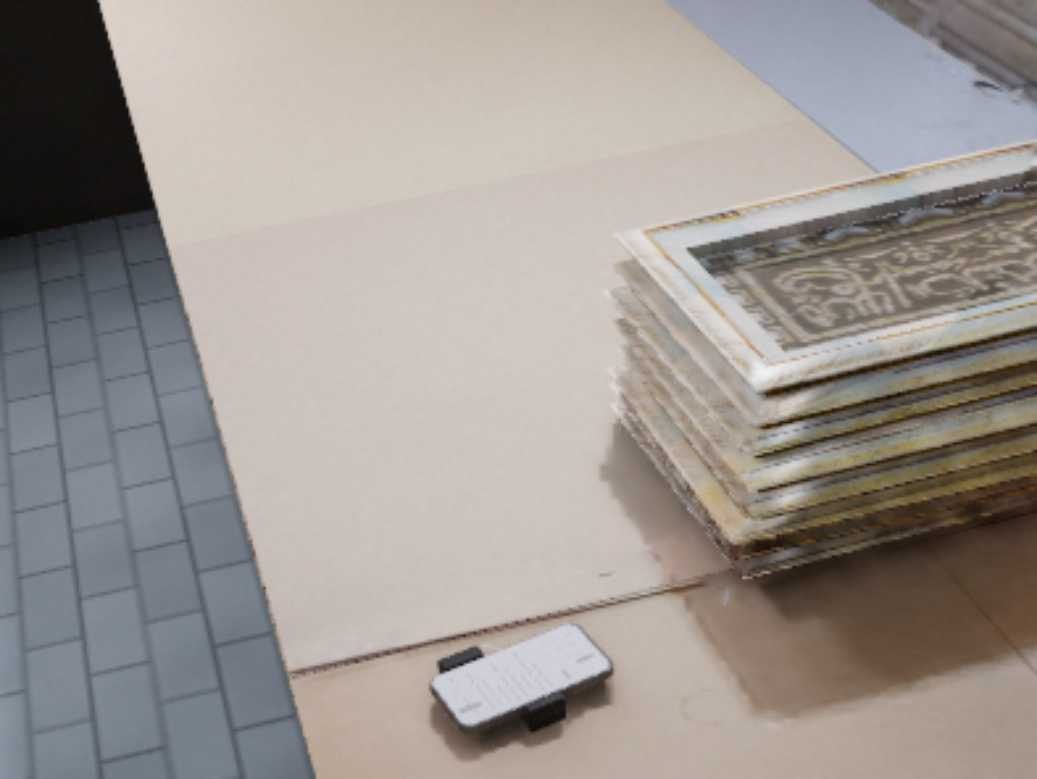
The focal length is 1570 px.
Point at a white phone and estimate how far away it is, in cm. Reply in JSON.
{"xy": [522, 667], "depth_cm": 121.4}
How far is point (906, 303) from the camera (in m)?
1.26
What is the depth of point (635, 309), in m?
1.36
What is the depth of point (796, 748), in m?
1.15
